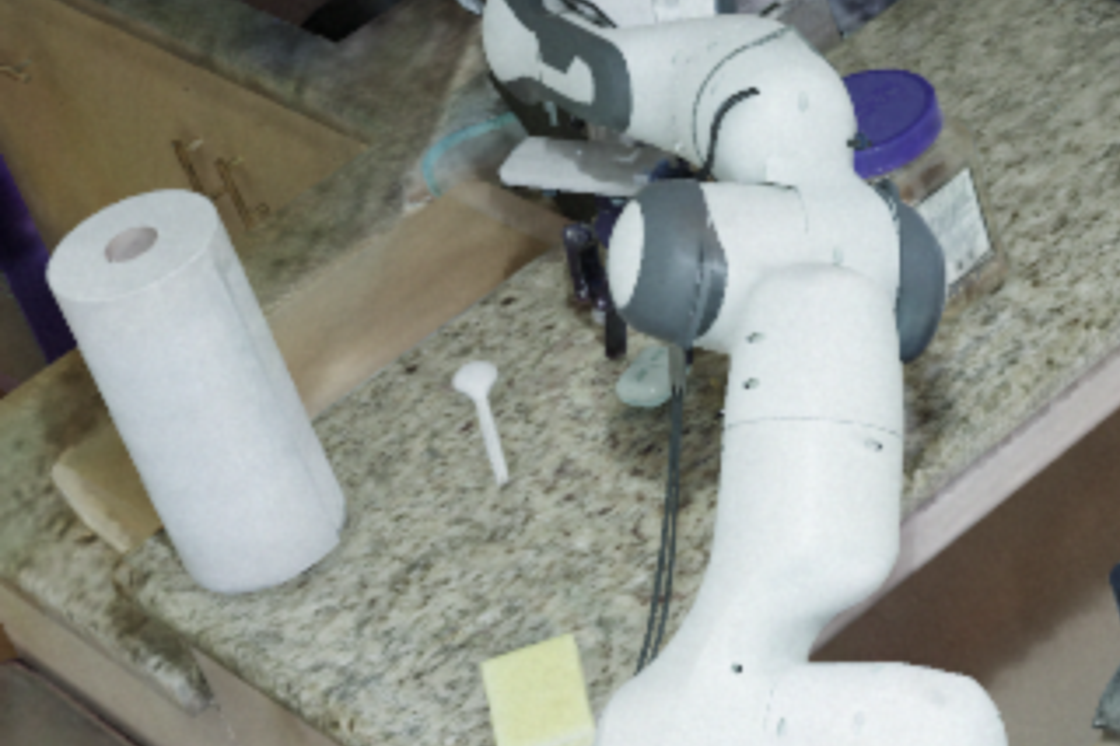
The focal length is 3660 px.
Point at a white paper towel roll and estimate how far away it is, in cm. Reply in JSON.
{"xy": [239, 513], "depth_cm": 270.8}
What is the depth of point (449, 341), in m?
2.952
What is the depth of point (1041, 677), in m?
3.579
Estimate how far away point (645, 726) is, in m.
2.171
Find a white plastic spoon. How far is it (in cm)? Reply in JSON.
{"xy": [477, 390], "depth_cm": 287.1}
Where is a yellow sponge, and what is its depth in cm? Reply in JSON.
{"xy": [537, 695], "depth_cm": 253.9}
